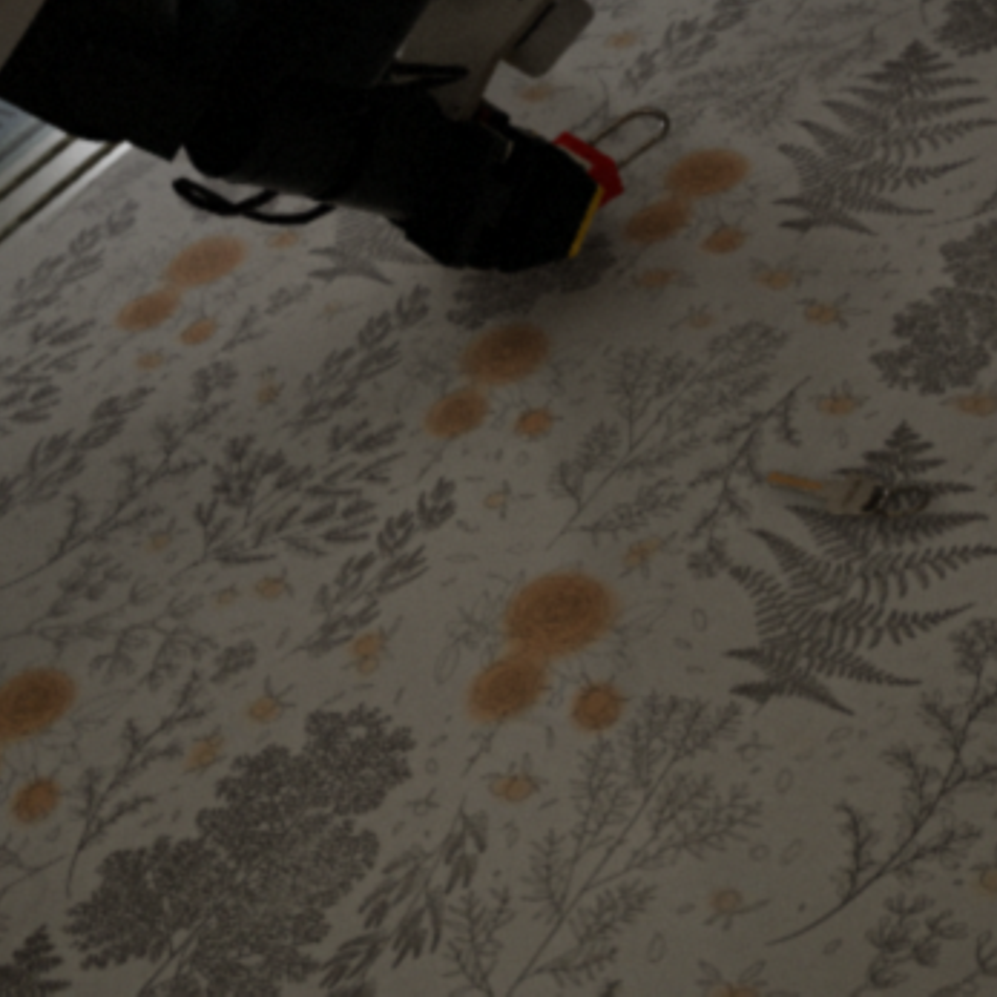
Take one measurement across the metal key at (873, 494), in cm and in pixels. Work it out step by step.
Actual size ≈ 5.3 cm
Opposite edges: (796, 494), (928, 494)
Size in the image = 928 - 796 = 132 px
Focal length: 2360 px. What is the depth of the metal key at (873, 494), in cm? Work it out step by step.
Distance from the camera = focal length · actual size / size in the image = 2360 · 5.3 / 132 = 94.8 cm
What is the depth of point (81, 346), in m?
1.143
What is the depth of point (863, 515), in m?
0.933
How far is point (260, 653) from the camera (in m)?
0.952
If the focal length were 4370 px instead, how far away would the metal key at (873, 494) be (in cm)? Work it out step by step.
Distance from the camera = focal length · actual size / size in the image = 4370 · 5.3 / 132 = 175.5 cm
